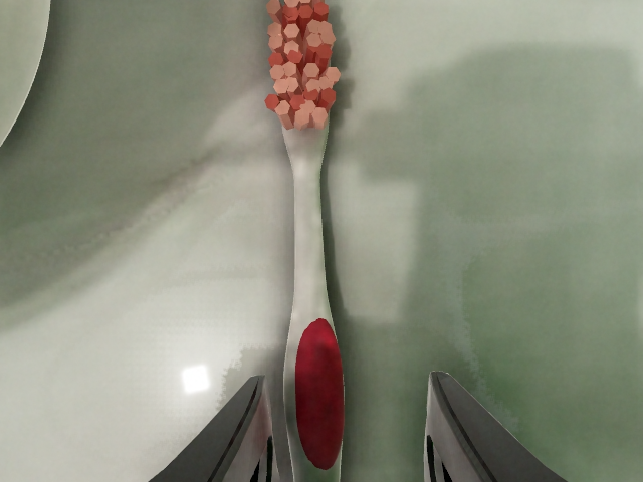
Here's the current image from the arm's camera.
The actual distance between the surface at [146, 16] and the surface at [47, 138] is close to 0.040m.
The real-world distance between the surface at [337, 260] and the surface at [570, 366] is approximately 0.062m.
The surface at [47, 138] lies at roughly 0.117m from the camera.
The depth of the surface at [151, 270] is 0.114m.
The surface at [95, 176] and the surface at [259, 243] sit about 0.045m from each other.
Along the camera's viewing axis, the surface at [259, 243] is 0.114m out.
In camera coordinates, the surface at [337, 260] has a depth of 0.113m.
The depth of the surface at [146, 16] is 0.118m.
